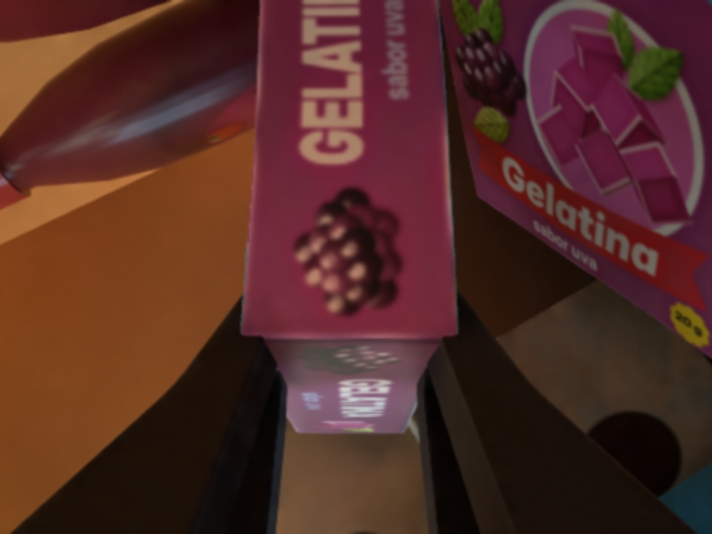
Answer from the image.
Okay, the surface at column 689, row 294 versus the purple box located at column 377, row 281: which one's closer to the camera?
the purple box located at column 377, row 281

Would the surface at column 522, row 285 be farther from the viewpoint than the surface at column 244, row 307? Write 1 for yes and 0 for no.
1

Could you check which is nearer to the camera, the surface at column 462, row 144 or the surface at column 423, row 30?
the surface at column 423, row 30

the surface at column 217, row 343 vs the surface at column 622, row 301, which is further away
the surface at column 622, row 301

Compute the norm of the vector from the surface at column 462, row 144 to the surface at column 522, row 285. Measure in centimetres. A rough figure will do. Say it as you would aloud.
six centimetres

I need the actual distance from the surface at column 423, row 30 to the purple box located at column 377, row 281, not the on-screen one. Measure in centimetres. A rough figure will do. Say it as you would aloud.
four centimetres

